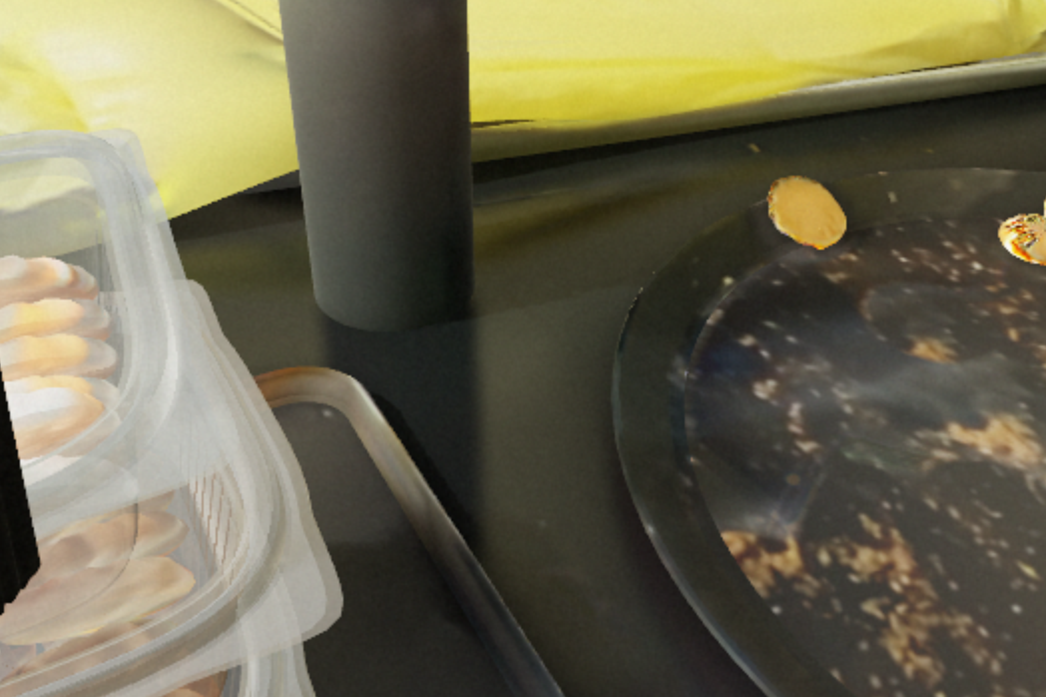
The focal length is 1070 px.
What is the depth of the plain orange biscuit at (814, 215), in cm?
51.6
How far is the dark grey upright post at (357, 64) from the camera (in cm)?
40.9
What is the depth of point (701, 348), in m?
0.45
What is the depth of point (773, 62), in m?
0.63
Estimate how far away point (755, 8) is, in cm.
68.4
